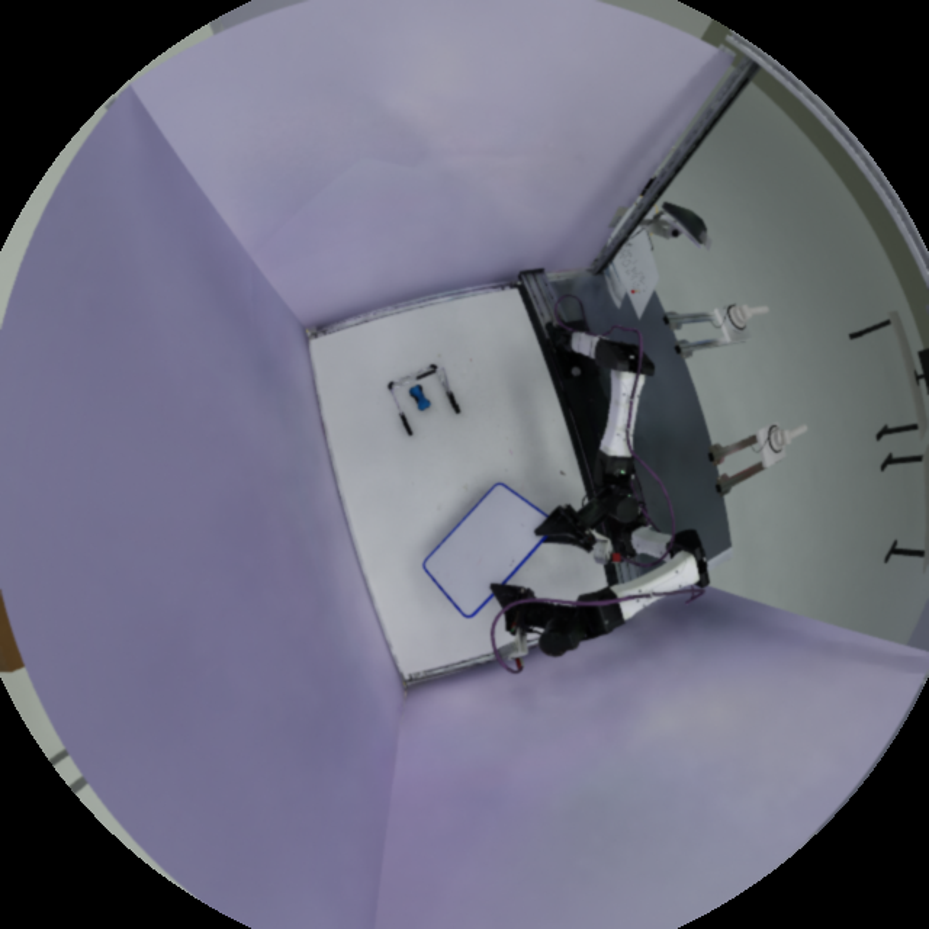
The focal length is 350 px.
### Whats the length of the whiteboard at [475, 561]
I'd guess 11.8 in.

### Depth to the whiteboard at [475, 561], please.
31.9 in from the camera.

